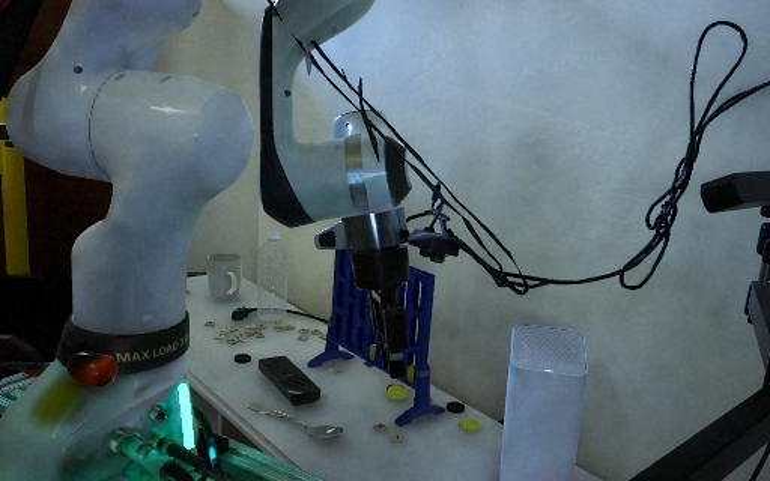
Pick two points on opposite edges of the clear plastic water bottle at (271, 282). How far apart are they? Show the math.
Real size ≈ 18.3 cm
Edges: (271, 321), (273, 239)
Size in pixels = √((273 - 271)² + (321 - 239)²) = 82 px
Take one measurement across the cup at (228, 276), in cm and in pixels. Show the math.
Real size ≈ 7.9 cm
Edges: (207, 276), (242, 276)
Size in pixels = 242 - 207 = 35 px
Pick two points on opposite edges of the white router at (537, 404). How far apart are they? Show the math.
Real size ≈ 10.0 cm
Edges: (505, 401), (581, 408)
Size in pixels = √((581 - 505)² + (408 - 401)²) = 76 px
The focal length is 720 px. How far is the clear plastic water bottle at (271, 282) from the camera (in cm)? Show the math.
Depth = focal length × real size / size in pixels = 720 × 18.3 / 82 = 160.7 cm
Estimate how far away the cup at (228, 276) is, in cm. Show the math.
Depth = focal length × real size / size in pixels = 720 × 7.9 / 35 = 162.5 cm
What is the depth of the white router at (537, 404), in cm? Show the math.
Depth = focal length × real size / size in pixels = 720 × 10.0 / 76 = 94.7 cm
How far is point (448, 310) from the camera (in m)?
1.349
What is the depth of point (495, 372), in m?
1.261
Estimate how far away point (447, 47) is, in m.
1.285
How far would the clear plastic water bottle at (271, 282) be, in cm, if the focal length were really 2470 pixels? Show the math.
Depth = focal length × real size / size in pixels = 2470 × 18.3 / 82 = 551.2 cm
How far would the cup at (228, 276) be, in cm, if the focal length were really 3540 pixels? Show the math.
Depth = focal length × real size / size in pixels = 3540 × 7.9 / 35 = 799.0 cm
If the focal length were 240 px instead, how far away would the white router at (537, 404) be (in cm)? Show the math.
Depth = focal length × real size / size in pixels = 240 × 10.0 / 76 = 31.6 cm
